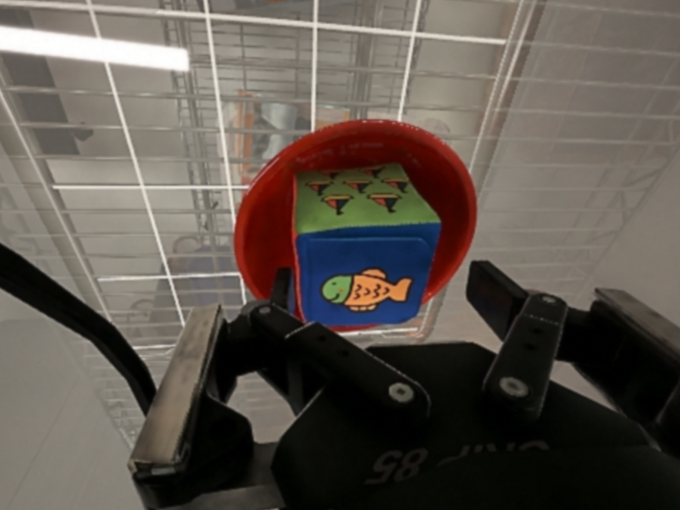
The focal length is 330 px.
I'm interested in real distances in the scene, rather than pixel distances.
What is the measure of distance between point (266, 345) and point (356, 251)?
77 millimetres

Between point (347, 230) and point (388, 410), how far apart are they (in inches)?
4.32

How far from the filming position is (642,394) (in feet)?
0.327

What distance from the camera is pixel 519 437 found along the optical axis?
0.071m

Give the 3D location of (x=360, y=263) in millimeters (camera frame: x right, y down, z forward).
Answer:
(10, 5, 178)

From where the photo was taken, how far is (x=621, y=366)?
4.65 inches

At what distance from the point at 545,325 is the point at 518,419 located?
3.7 cm

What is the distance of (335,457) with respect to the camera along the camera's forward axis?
0.066m

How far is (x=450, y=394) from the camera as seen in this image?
0.082 meters

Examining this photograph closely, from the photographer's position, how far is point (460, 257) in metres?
0.238

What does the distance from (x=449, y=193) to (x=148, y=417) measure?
0.209 m

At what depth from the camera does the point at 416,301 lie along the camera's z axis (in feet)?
0.652

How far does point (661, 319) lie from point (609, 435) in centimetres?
5.1

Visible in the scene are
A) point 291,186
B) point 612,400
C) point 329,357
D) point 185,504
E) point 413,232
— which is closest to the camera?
point 185,504

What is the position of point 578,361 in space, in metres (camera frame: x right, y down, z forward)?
(0.083, 0.038, 0.119)

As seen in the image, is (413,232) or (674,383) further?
(413,232)

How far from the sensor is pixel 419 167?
226 millimetres

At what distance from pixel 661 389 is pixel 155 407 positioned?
13.6cm

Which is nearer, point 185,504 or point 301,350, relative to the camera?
point 185,504

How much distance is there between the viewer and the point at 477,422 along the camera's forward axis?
0.074m

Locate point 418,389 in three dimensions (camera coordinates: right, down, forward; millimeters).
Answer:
(18, 31, 75)

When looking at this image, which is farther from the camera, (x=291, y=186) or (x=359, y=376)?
(x=291, y=186)

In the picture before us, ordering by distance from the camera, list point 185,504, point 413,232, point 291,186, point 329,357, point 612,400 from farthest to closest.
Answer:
point 291,186
point 413,232
point 612,400
point 329,357
point 185,504
